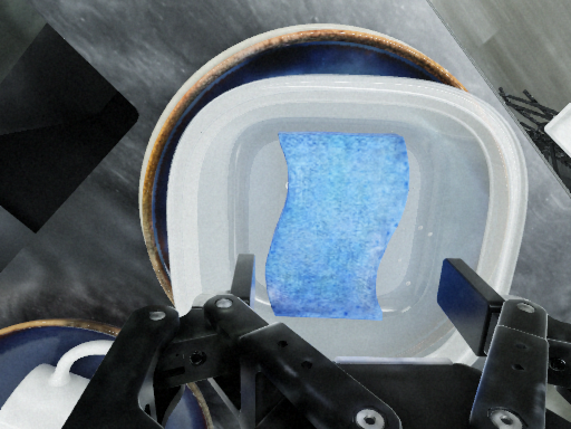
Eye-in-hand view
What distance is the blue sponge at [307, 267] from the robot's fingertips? Approximately 6.2 cm.
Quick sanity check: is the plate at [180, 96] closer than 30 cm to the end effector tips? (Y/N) Y.
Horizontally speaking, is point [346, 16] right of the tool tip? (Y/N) Y.
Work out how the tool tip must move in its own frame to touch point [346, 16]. 1.3 cm to the right, 11.8 cm up, 10.5 cm forward.
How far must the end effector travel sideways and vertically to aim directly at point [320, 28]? 0.6 cm to the left, 10.6 cm up.
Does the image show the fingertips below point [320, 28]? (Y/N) Y.
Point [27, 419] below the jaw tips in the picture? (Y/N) Y.
